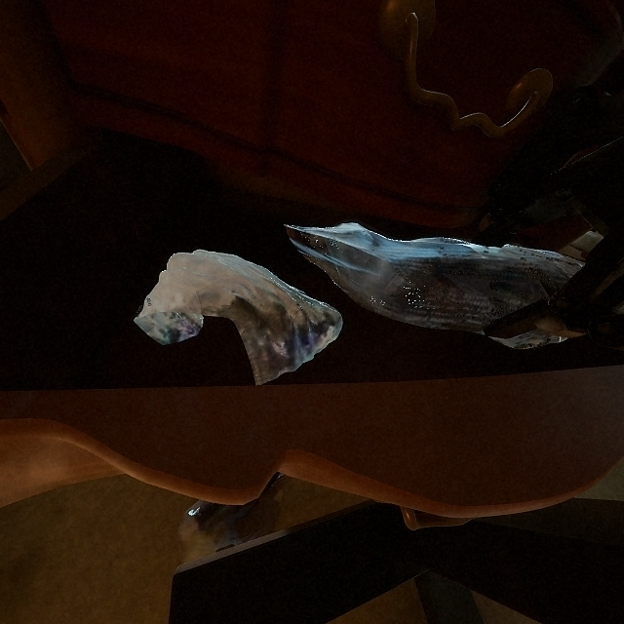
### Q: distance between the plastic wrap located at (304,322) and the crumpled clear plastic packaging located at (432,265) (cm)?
Roughly 9.3 cm.

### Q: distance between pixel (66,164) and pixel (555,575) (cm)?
Roughly 38.8 cm.

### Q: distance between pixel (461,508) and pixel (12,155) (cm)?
Roughly 50.3 cm.

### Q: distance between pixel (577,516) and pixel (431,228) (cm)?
Roughly 37.3 cm.

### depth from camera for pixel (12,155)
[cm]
Roughly 25.0 cm.

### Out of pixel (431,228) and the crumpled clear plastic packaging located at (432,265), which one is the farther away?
Pixel (431,228).

